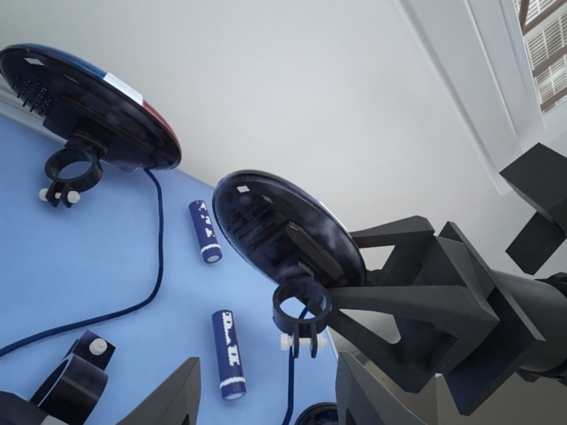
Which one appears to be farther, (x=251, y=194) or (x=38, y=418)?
(x=251, y=194)

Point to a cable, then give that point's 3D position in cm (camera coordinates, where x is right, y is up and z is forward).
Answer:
(131, 310), at (-7.9, -5.0, 18.3)

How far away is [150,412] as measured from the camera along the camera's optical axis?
0.237ft

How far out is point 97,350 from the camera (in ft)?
0.461

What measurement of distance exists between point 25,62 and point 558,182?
271mm

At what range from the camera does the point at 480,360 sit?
19.1 cm

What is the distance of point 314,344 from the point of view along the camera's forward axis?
0.138 m

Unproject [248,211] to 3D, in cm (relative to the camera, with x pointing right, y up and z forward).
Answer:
(-1.6, 0.1, 16.7)

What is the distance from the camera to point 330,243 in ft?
0.594

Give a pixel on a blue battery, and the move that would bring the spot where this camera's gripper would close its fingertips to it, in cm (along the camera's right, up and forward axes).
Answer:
[226, 375], offset (-2.7, -4.2, 8.9)

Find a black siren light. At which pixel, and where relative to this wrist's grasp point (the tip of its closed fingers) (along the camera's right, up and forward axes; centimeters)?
(244,214), offset (-1.4, 4.7, 6.2)

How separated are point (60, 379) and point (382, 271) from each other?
194 mm

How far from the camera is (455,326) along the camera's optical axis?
0.563 ft

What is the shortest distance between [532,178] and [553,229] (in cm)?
3.1

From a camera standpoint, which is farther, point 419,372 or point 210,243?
point 210,243

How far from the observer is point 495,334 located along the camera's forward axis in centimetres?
18.6

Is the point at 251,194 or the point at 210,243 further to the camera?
the point at 210,243

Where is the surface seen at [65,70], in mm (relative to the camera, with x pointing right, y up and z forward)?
(-116, 76, 189)

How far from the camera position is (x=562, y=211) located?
162 mm

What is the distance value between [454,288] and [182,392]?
0.148m
